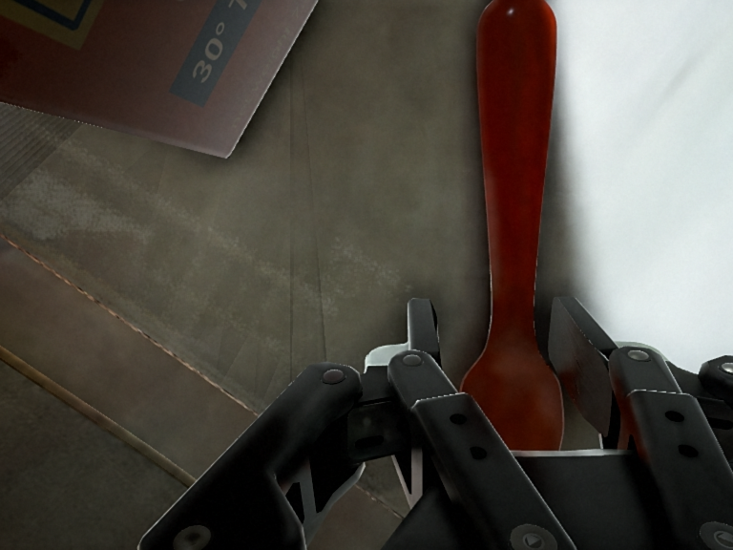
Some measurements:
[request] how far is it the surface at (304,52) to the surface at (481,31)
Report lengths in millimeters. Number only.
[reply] 55
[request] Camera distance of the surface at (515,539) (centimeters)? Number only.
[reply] 7.0
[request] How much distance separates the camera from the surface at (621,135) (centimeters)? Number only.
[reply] 16.1
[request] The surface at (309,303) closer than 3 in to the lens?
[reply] no
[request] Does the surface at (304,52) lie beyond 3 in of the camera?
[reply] yes
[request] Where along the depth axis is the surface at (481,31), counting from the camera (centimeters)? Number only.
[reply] 15.7
